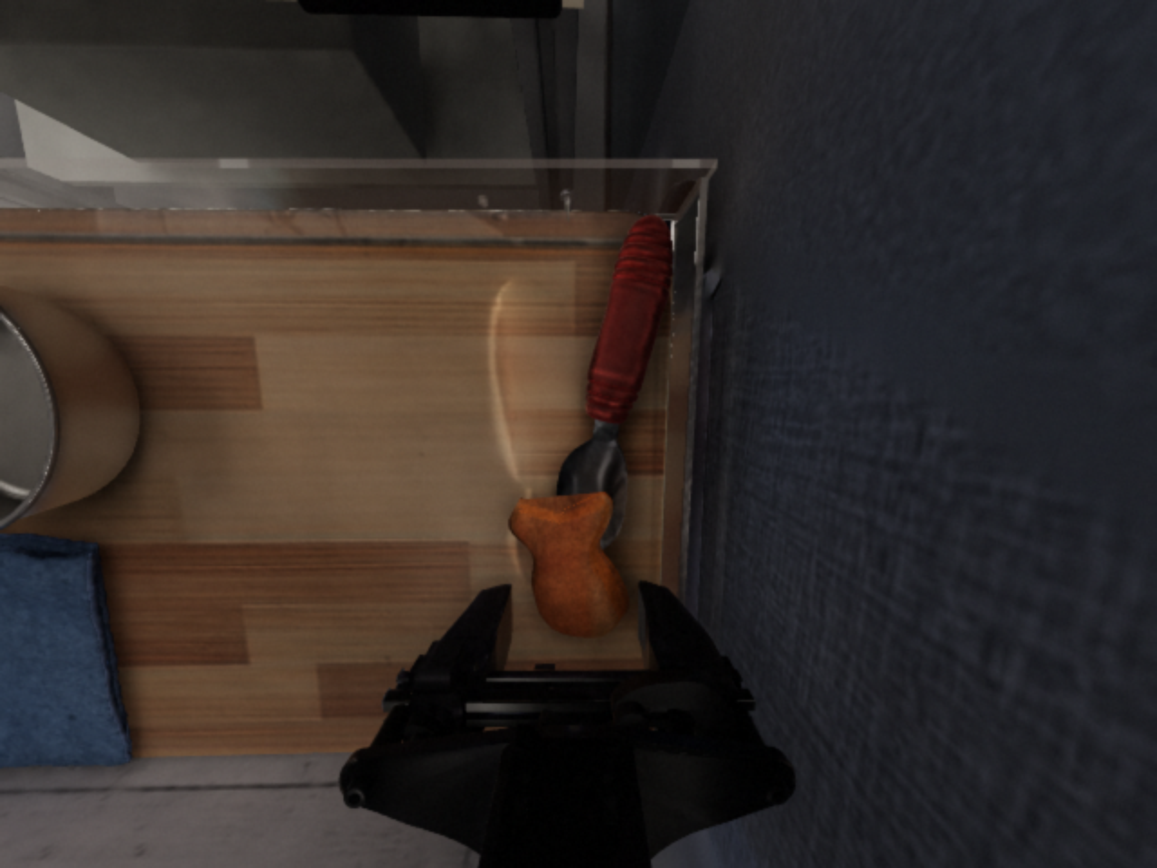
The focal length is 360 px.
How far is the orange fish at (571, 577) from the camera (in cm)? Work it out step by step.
True size ≈ 6.5 cm
Edge pixels: (557, 495), (581, 636)
Apparent size = √((581 - 557)² + (636 - 495)²) = 143 px
Depth = focal length · true size / apparent size = 360 · 6.5 / 143 = 16.4 cm
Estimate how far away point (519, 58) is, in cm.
23.6
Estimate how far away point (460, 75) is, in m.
0.441
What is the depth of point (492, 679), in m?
0.105
